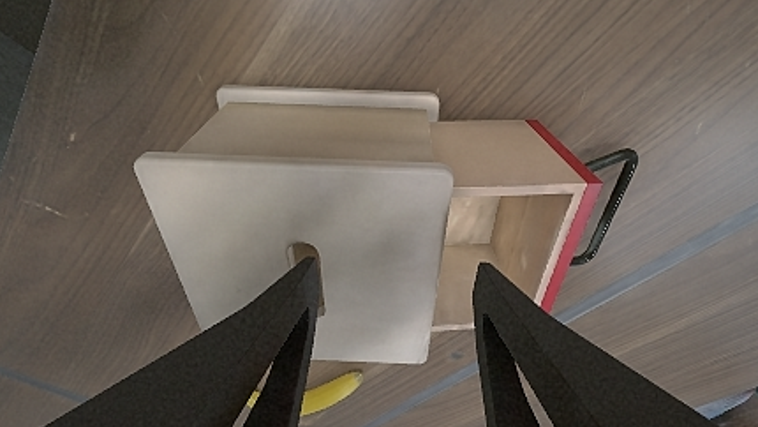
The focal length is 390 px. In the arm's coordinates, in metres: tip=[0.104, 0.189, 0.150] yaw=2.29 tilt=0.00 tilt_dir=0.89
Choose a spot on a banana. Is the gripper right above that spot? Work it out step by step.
Banana: pixel (325, 399)
Where the gripper would land: (400, 84)
Error right in the picture ≈ -0.075 m
Error up in the picture ≈ -0.359 m
Picture right, in the arm's axes = (cos(yaw), sin(yaw)) = (cos(2.29), sin(2.29)) = (-0.659, 0.752)
Picture up, in the arm's axes = (-sin(yaw), cos(yaw)) = (-0.752, -0.659)
Move = error right × picture right + error up × picture up = -0.075 × (-0.659, 0.752) + (-0.359) × (-0.752, -0.659) = (0.319, 0.180) m
New position = tip + move = (0.104, 0.189) + (0.319, 0.180) = (0.423, 0.369) m
Length of the move = √(0.319² + 0.180²) = 0.366 m
Lined up (within 0.02 m)? 0.366 ≥ 0.02, so no
